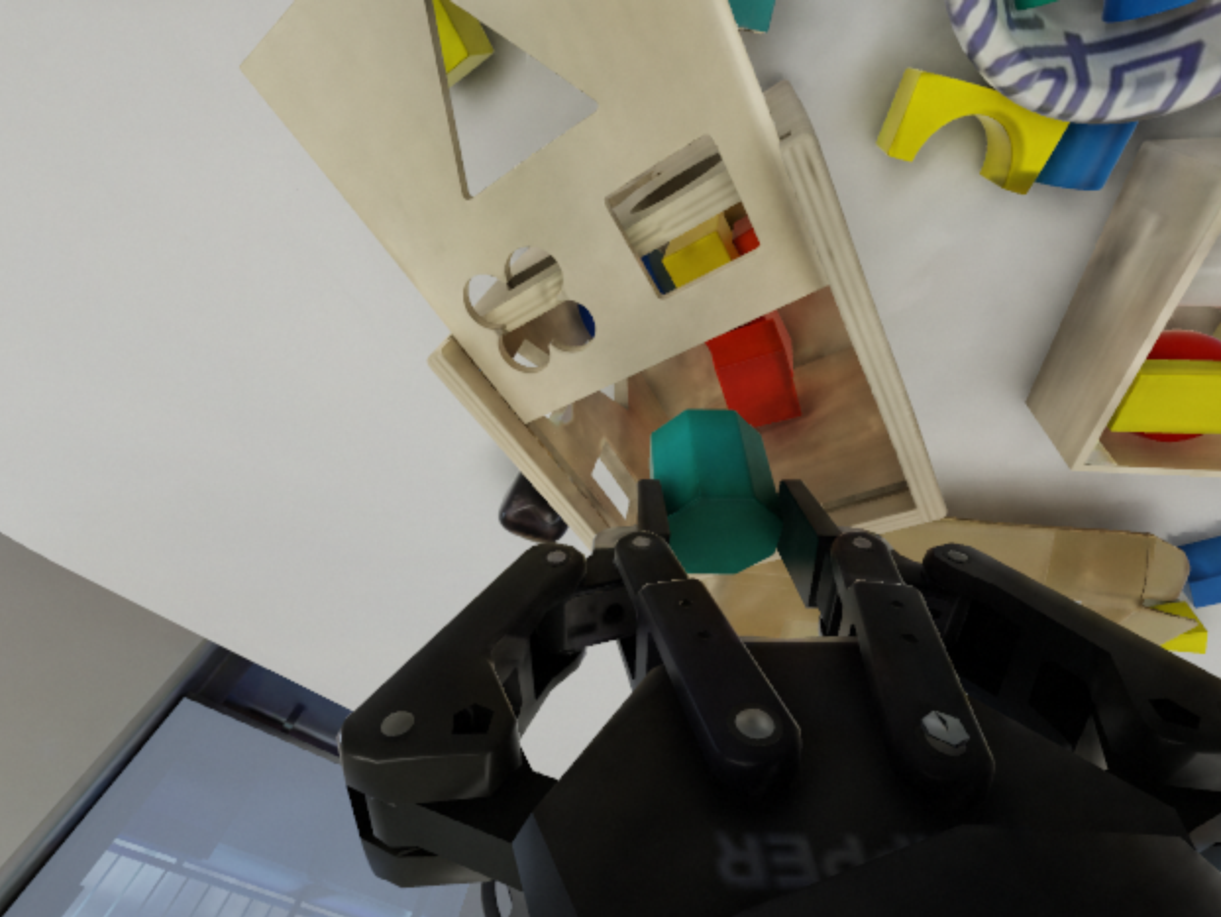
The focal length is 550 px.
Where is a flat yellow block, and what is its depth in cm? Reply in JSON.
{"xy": [1149, 397], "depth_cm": 24.1}
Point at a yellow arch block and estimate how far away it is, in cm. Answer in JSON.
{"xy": [947, 101], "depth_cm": 21.4}
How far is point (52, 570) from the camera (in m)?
1.416
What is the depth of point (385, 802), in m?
0.073
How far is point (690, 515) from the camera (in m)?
0.159
